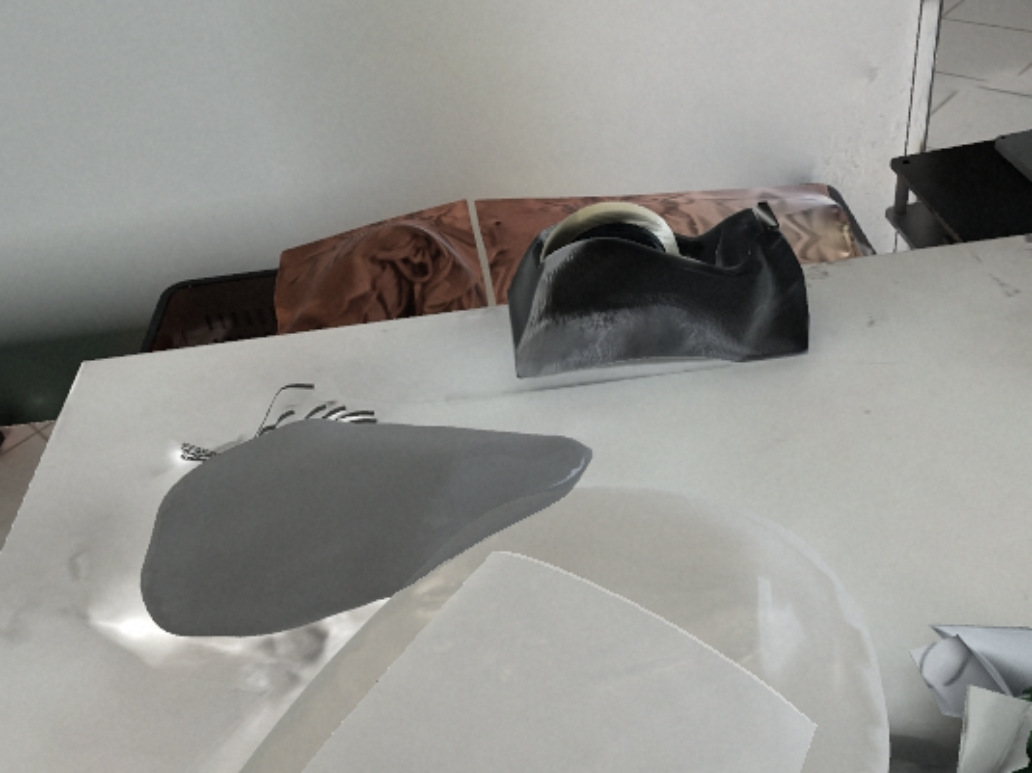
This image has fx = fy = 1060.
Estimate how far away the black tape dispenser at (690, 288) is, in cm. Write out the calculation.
True size ≈ 19.5 cm
Endpoints: (509, 309), (804, 276)
Size in the image = √((804 − 509)² + (309 − 276)²) = 297 px
Distance from the camera = focal length × true size ÷ size in the image = 1060 × 19.5 ÷ 297 = 69.6 cm
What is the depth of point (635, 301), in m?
0.692
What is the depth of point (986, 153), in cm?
158.7
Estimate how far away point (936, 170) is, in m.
1.574
